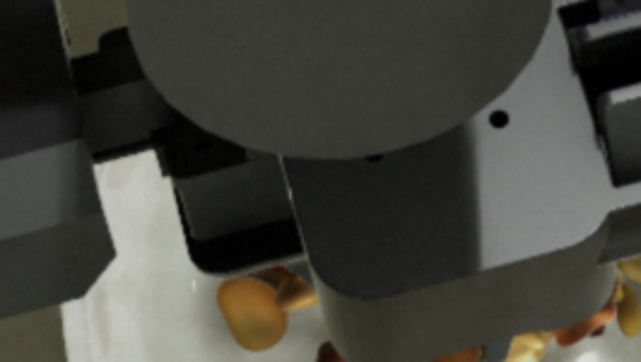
> quick check: point [90, 25] or point [439, 162] closer to cam?
Point [439, 162].
> Range to point [353, 167]? A rough figure will do.
Approximately 52 cm.
> Would you say point [78, 47] or point [30, 305] is farther from the camera?
Point [78, 47].
